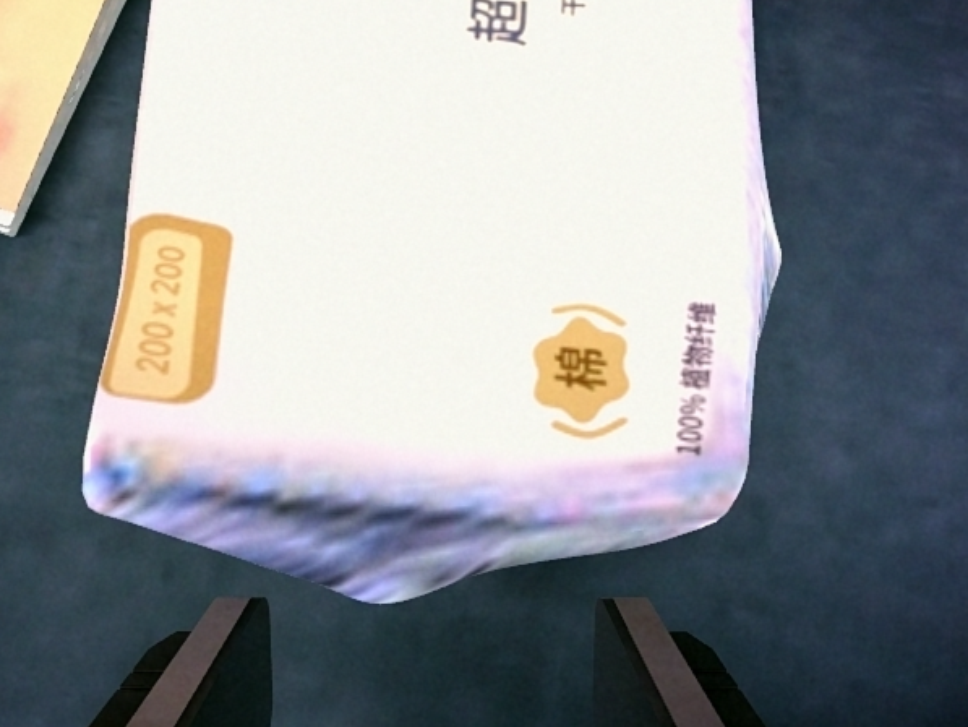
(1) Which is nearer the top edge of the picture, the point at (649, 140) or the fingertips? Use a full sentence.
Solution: The point at (649, 140) is closer to the top edge than the fingertips.
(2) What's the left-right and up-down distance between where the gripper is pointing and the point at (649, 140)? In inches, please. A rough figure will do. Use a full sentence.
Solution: To point right at the point at (649, 140), I need to shift 1 inch to the right and 3 inches up.
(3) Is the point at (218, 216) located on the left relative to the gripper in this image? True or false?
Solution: true
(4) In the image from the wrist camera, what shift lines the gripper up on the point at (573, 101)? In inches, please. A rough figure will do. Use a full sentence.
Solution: The lateral and vertical move bringing the gripper in line with the point at (573, 101) is 1 inch to the right and 3 inches up.
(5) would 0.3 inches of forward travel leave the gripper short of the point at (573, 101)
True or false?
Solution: true
